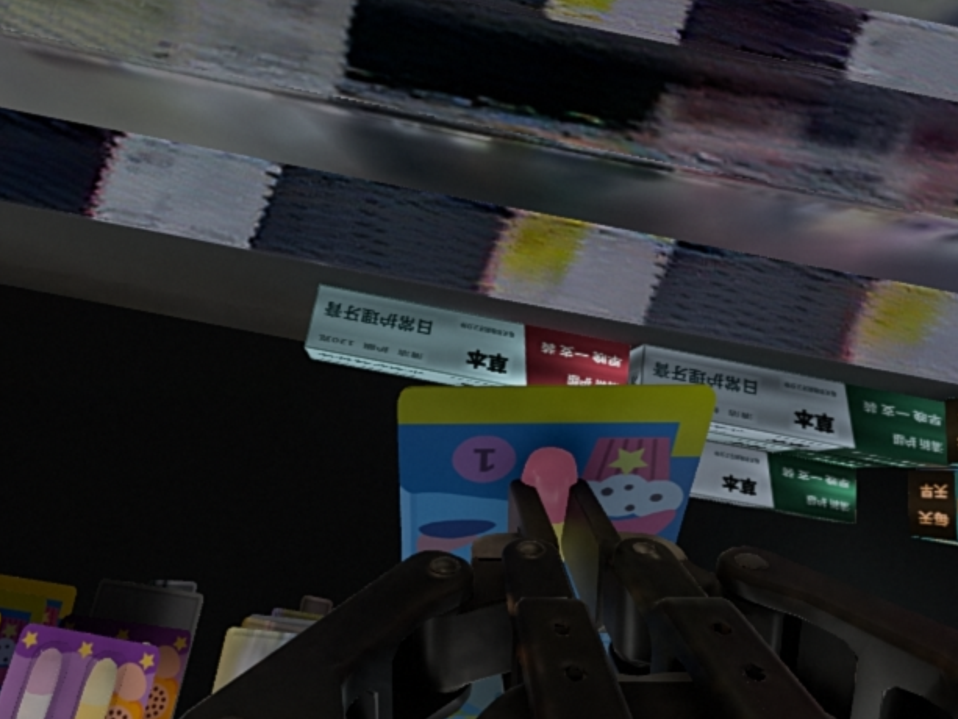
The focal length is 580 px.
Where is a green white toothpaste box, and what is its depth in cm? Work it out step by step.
Pixel: (783, 488)
Edges: (772, 510), (782, 455)
Span in pixels = √((782 - 772)² + (510 - 455)²) = 56 px
Real span ≈ 4.7 cm
Distance = focal length × real span / span in pixels = 580 × 4.7 / 56 = 48.7 cm
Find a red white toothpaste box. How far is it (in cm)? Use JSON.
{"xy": [468, 361], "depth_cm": 40.4}
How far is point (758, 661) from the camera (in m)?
0.080
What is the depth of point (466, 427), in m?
0.156
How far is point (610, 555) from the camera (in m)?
0.124
